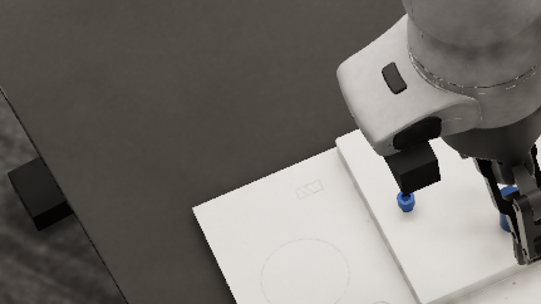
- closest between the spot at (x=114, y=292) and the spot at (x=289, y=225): the spot at (x=289, y=225)
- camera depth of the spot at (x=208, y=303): 1.59 metres
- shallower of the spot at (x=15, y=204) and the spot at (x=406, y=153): the spot at (x=406, y=153)
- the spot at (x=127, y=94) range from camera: 1.69 metres
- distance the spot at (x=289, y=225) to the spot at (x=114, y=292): 0.89 metres
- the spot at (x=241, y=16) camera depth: 1.72 metres
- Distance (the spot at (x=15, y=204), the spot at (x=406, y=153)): 1.24 metres
